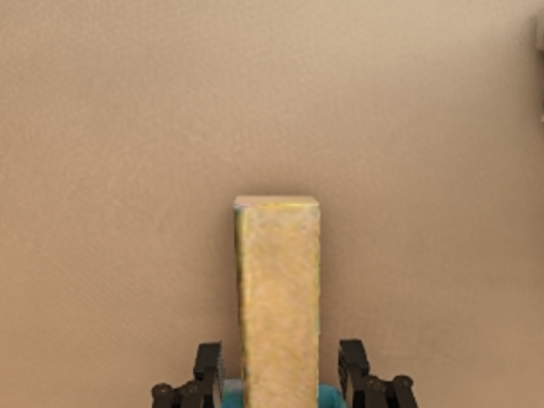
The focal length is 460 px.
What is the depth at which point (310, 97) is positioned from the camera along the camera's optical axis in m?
0.201

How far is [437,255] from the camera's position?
0.689 ft

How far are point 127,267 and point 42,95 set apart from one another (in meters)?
0.094

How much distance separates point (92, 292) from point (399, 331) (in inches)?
6.05

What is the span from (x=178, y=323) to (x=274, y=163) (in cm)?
8.9

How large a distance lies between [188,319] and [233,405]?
0.050 meters

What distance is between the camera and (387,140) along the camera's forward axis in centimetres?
20.3

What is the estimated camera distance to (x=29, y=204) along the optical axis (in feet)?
0.673

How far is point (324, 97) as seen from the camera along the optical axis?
201mm

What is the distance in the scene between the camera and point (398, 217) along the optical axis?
0.207 metres

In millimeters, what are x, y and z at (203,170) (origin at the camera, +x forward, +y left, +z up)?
(204, 31, 15)

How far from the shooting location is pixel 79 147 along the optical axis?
0.202 metres

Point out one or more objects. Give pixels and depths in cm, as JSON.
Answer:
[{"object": "light wooden stick", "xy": [260, 251], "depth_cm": 17.7}]

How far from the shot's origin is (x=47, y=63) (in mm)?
197

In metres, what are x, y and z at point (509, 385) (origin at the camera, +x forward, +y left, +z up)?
(0.220, -0.134, -0.099)
